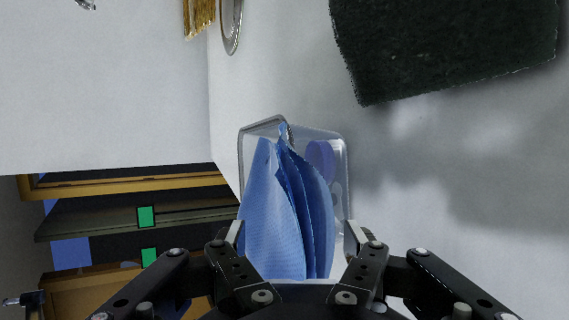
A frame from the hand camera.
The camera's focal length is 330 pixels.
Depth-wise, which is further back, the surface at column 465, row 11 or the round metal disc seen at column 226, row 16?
The round metal disc seen at column 226, row 16
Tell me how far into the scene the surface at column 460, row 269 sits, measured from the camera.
~16.5 cm
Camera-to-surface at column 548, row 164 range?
~12.4 cm
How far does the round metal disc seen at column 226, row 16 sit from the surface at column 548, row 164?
~59.4 cm
